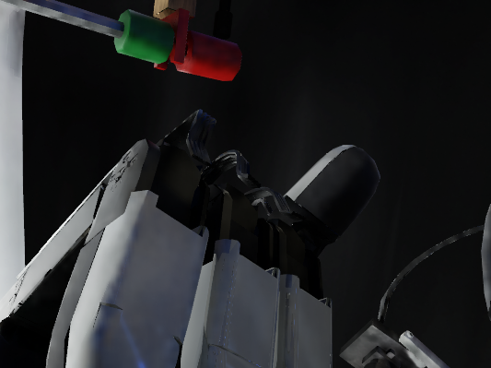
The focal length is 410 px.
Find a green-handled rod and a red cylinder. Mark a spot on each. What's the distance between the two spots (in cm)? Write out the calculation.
Green-handled rod: pixel (136, 28), depth ≈ 19.1 cm
Red cylinder: pixel (223, 60), depth ≈ 21.8 cm
Offset in the image plane ≈ 4.2 cm
Depth offset = 21.8 - 19.1 = 2.7 cm
Total distance = √(offset in the image plane² + depth offset²) = √(4.2² + 2.7²) = 5.0 cm
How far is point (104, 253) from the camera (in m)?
0.062
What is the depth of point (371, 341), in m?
0.255
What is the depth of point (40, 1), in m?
0.174
